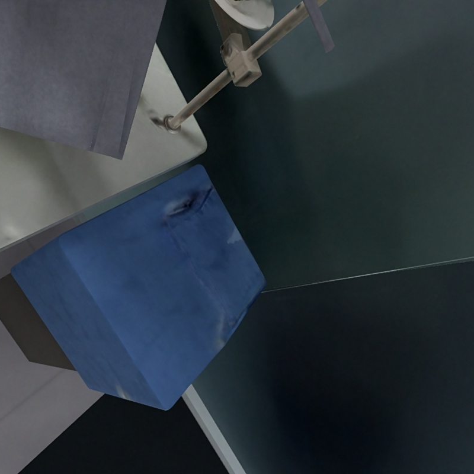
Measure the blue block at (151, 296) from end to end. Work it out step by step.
Actual size ≈ 39.6 cm
Endpoints: (65, 354), (241, 237)
Size in the image = sqrt((241 - 65)^2 + (354 - 237)^2) = 211 px
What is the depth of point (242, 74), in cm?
43.6
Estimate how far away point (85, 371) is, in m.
0.661
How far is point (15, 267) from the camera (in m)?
0.635
